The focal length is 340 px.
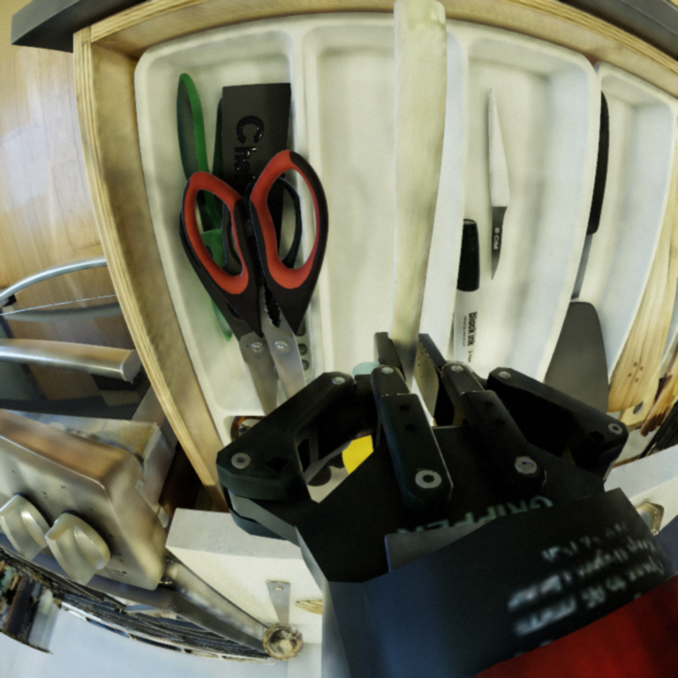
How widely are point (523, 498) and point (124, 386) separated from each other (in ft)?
1.13

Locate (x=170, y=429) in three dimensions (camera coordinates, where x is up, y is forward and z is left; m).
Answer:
(-0.081, 0.274, 0.151)

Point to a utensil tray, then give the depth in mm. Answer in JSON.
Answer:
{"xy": [618, 237], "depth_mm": 228}

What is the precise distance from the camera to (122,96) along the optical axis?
13.1 centimetres

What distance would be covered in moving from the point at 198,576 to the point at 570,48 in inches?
19.81

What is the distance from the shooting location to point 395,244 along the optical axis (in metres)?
0.13

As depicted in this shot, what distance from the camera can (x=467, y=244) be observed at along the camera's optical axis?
0.722ft

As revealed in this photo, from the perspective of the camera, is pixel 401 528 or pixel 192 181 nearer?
pixel 401 528

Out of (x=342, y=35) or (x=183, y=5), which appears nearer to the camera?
(x=183, y=5)

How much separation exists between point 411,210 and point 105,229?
0.505 feet

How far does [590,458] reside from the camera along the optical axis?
79 mm

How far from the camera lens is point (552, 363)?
0.874 feet

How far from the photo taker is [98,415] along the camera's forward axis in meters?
0.27

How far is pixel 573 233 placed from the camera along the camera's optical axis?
0.19 metres

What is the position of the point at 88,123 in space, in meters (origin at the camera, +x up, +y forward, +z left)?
(0.108, 0.114, 0.125)

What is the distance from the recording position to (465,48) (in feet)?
0.43

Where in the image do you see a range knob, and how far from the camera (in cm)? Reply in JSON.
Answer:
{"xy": [72, 547], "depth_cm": 15.8}

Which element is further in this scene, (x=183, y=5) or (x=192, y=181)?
(x=192, y=181)

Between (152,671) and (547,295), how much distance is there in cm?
105.5
